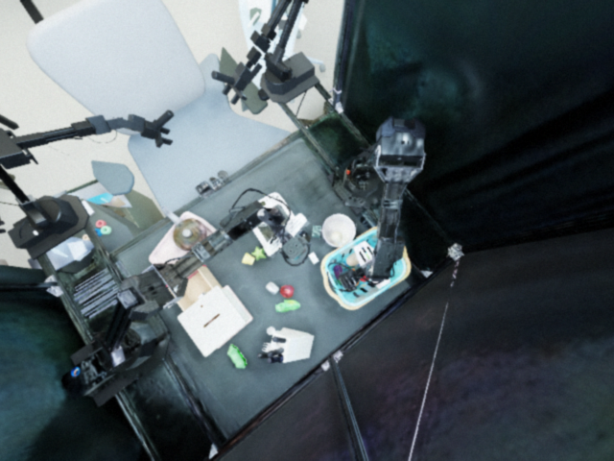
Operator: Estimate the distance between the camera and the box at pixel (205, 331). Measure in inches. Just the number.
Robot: 30.6
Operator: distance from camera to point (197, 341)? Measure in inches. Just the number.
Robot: 30.4
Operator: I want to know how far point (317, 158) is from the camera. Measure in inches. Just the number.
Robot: 39.5
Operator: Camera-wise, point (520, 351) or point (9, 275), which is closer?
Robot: point (520, 351)
